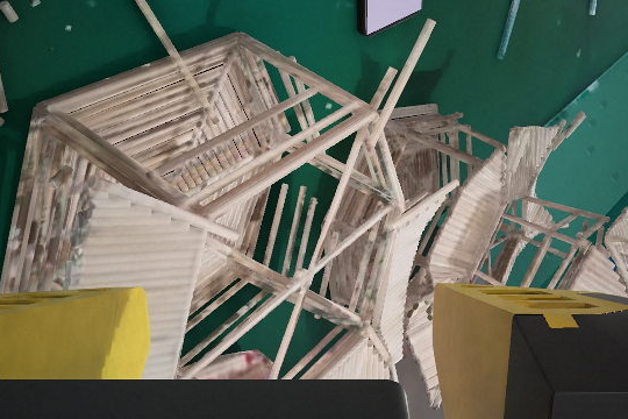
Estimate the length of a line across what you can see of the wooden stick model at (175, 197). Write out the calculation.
Real size ≈ 25.5 cm
Edges: (16, 195), (444, 201)
Apparent size = √((444 - 16)² + (201 - 195)²) = 428 px
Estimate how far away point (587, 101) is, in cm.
97.5
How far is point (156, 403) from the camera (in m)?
0.066
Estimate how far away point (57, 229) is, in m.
0.355
